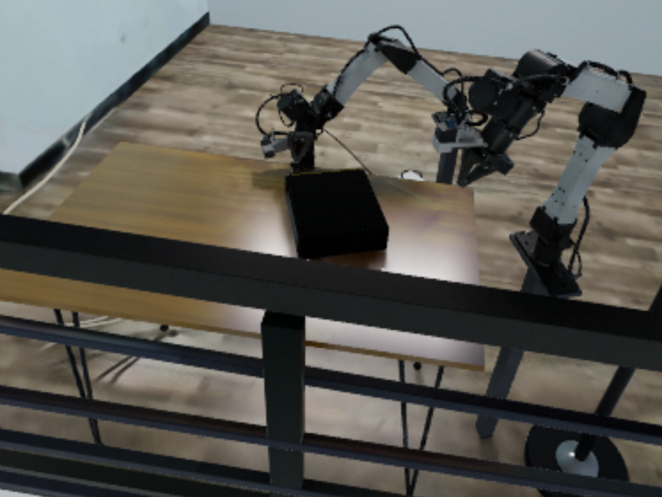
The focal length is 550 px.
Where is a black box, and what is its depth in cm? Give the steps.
Position in the image: (315, 215)
Opposite edges: (289, 217), (379, 206)
Size in the image = √((379 - 289)² + (217 - 206)²) = 91 px
True size ≈ 21.8 cm
Depth = focal length · true size / size in the image = 550 · 21.8 / 91 = 131.8 cm
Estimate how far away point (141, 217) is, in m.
1.332
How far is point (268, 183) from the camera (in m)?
1.481
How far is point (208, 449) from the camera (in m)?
1.613
